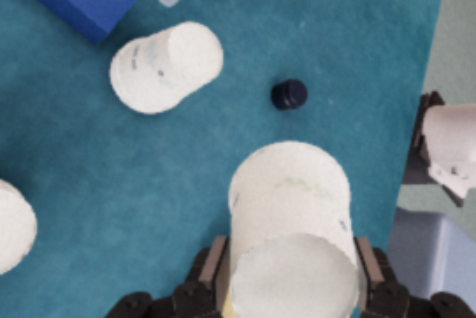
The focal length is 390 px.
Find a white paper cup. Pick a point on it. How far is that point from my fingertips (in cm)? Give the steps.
Where the fingertips would meet: pixel (291, 257), depth ≈ 18.5 cm
White paper cup: pixel (276, 185), depth ≈ 18.7 cm
Ahead = object depth - fingertip depth = 18.7 - 18.5 = 0.2 cm
Right of the fingertips ≈ -0.7 cm
Down from the fingertips ≈ -3.4 cm
Distance = √(ahead² + right² + down²) = √(0.2² + (-0.7)² + (-3.4)²) = 3.5 cm
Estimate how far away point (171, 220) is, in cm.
39.7
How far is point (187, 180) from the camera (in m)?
0.415
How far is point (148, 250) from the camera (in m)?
0.377
